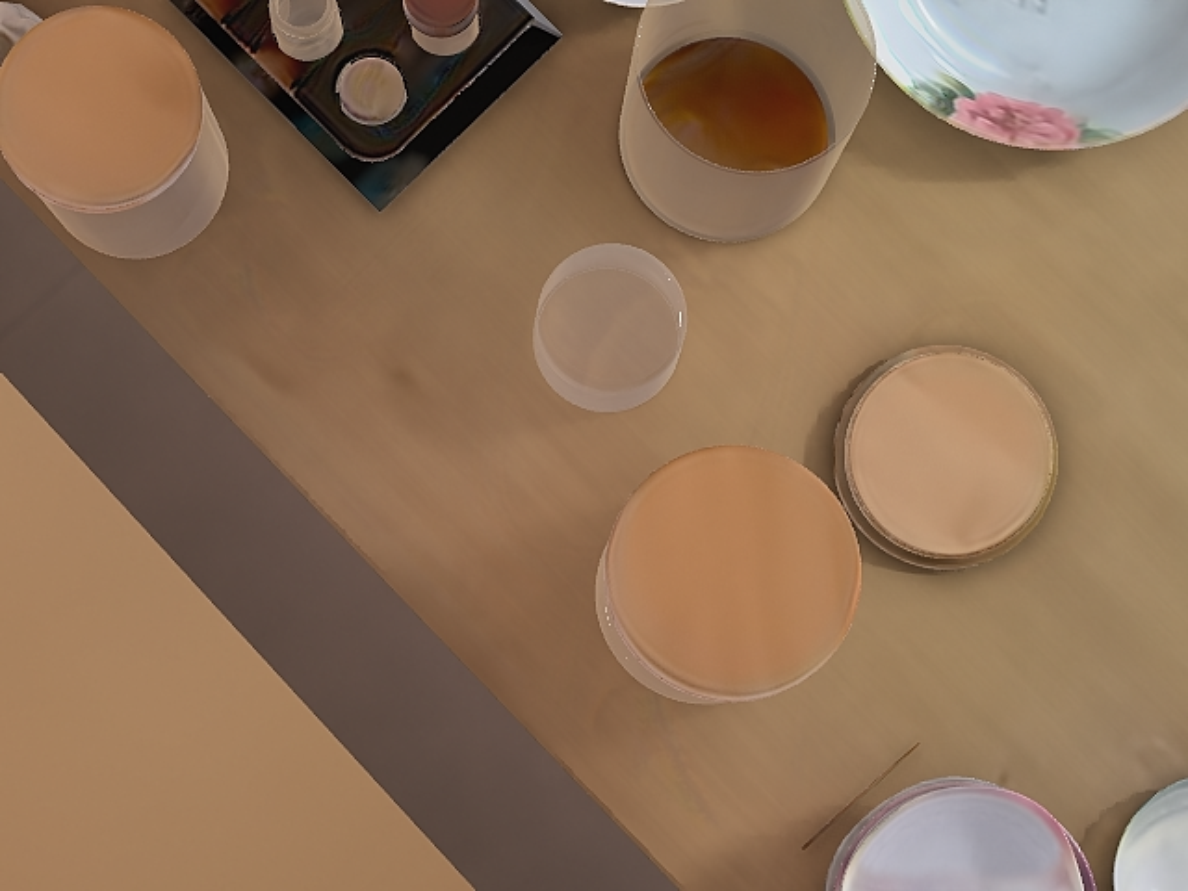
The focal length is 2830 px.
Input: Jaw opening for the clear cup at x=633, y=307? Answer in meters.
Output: 0.06 m
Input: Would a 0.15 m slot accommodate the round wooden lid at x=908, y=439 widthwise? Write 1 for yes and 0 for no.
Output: 1
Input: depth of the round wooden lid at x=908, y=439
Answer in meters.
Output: 1.26 m
